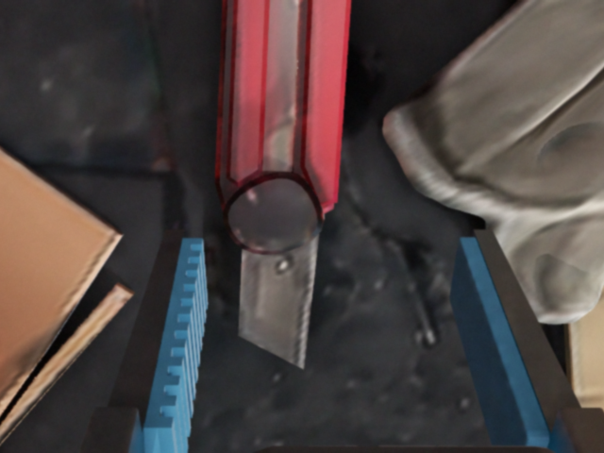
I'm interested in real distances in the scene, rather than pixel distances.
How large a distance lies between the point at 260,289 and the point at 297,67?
65 millimetres

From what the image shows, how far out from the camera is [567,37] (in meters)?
0.16

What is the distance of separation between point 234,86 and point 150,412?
0.12m

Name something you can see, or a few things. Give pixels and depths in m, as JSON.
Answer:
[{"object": "brown wooden board", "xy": [15, 235], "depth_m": 0.220}, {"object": "red utility knife", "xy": [283, 159], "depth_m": 0.205}]

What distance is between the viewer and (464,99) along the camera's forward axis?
0.18m

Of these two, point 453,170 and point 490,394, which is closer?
point 490,394

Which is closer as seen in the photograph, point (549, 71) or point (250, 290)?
point (549, 71)

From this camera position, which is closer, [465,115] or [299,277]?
[465,115]

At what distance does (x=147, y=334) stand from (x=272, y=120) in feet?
0.33

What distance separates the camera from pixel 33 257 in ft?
0.72

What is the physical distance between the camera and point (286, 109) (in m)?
0.20

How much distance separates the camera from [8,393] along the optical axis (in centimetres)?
23.0

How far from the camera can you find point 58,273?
8.73 inches

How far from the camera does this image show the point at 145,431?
0.10 meters

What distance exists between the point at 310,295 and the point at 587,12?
0.11 m

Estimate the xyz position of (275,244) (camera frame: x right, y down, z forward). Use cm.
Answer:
(-0.8, 0.5, 20.6)

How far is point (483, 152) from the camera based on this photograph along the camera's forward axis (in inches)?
7.31

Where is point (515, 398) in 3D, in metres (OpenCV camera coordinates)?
(0.031, 0.025, 0.107)
